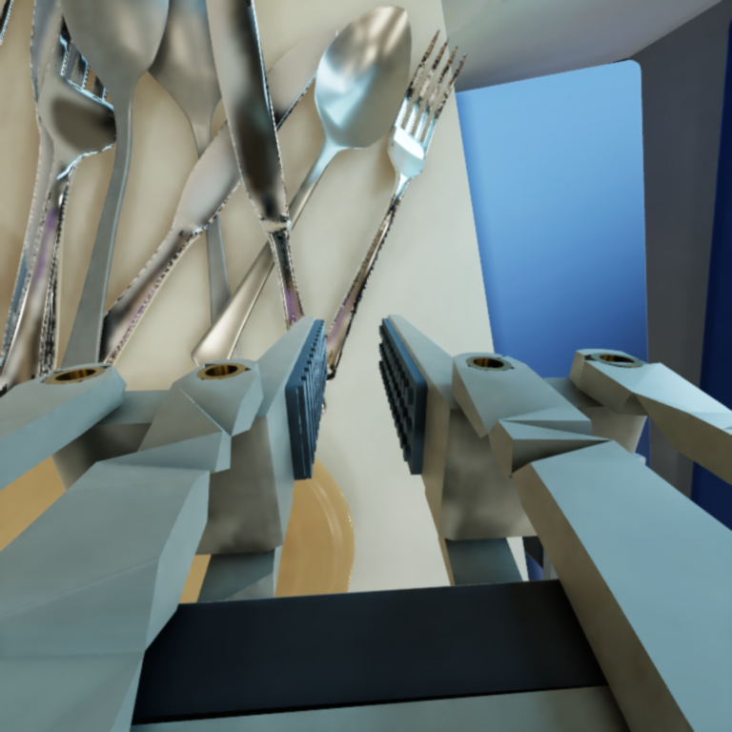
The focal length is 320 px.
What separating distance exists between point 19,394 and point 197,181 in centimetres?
15.0

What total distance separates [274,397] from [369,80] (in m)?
0.197

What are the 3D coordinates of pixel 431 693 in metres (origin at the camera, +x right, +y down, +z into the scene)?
(0.003, 0.016, 0.015)

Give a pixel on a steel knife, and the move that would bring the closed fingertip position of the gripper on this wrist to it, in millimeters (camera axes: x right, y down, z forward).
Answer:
[244, 109], offset (-46, -100, 26)

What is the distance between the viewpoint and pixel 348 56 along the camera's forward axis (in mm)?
157

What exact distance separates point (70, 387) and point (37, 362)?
0.154 metres

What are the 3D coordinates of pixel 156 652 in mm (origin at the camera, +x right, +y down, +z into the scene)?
(-11, 15, 17)

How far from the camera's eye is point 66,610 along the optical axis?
14 mm

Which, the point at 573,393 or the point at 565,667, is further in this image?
the point at 573,393

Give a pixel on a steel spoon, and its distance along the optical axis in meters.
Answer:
(350, 70), 0.161 meters

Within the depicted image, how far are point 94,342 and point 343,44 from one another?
0.605 ft

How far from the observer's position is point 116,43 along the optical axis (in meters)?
0.115

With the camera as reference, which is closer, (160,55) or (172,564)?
(172,564)

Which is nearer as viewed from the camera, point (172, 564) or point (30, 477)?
point (172, 564)

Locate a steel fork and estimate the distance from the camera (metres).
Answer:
(81, 133), 0.128 metres

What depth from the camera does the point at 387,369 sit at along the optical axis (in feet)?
0.273

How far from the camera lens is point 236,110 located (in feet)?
0.426

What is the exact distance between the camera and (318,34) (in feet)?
0.487

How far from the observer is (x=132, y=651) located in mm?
14

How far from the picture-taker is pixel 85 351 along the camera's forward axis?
14.7cm
